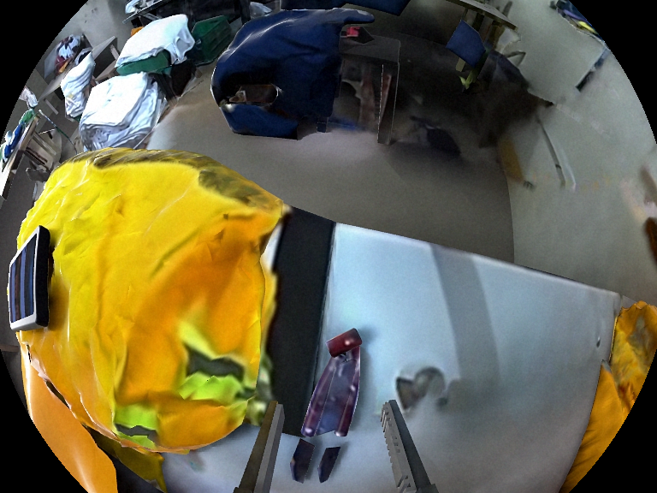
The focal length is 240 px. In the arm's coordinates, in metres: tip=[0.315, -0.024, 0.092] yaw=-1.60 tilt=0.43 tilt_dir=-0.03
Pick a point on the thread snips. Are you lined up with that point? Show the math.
Thread snips: pixel (324, 412)
Where the gripper would land: (332, 398)
Offset right in the picture ≈ -0.005 m
Offset up in the picture ≈ -0.010 m
Picture right, in the arm's axes = (cos(yaw), sin(yaw)) = (cos(-1.60), sin(-1.60)) = (-0.029, -1.000)
Picture up, in the arm's axes = (-sin(yaw), cos(yaw)) = (1.000, -0.029)
Move = offset right × picture right + offset up × picture up = -0.005 × (-0.029, -1.000) + (-0.010) × (1.000, -0.029) = (-0.010, 0.005) m
Target = tip + move = (0.315, -0.024) + (-0.010, 0.005) = (0.305, -0.019) m
Distance to move = √((-0.010)² + 0.005²) = 0.011 m
Lined up (within 0.02 m)? 0.011 < 0.02, so yes
